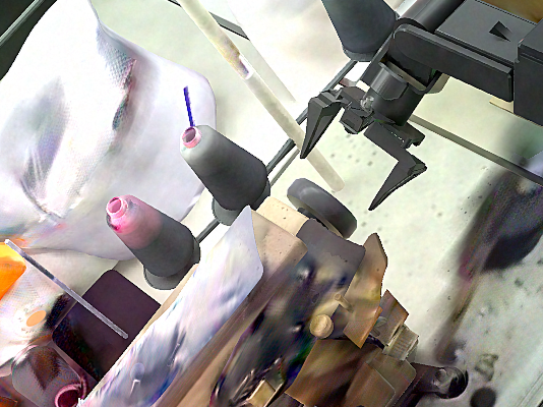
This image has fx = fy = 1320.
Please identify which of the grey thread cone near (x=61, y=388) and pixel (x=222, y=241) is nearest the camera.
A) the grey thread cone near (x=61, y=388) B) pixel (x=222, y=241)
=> B) pixel (x=222, y=241)
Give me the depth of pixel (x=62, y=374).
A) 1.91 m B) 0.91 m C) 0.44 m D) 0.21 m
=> A) 1.91 m
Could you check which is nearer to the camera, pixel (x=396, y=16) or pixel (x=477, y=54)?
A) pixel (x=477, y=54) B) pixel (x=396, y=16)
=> A) pixel (x=477, y=54)
